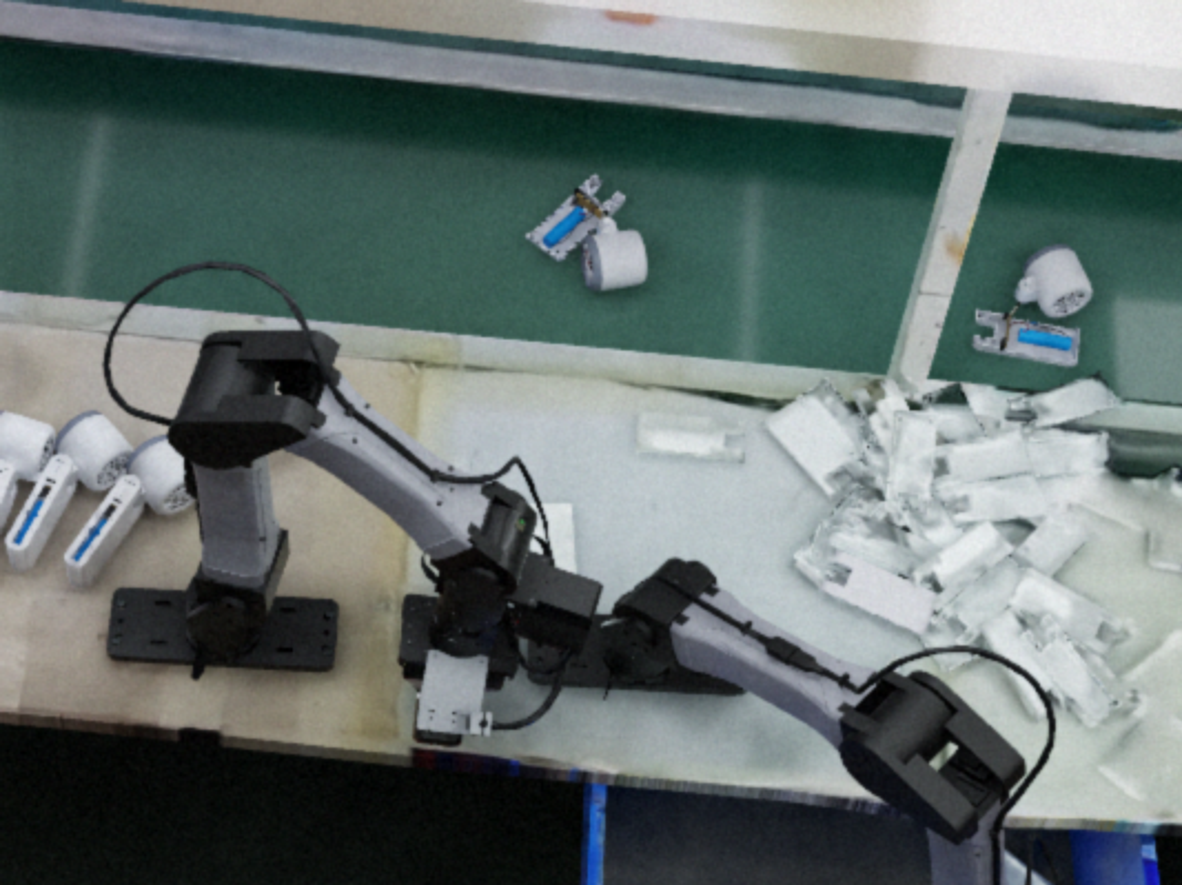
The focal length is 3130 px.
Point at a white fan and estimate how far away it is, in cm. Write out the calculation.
Pixel: (1052, 287)
Endpoints: (1034, 253), (1066, 317)
Apparent span = √((1066 - 1034)² + (317 - 253)²) = 72 px
Actual span ≈ 7.2 cm
Depth = focal length × actual span / apparent span = 3130 × 7.2 / 72 = 313.0 cm
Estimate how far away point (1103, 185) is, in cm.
320.3
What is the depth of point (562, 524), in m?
2.876
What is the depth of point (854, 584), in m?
2.861
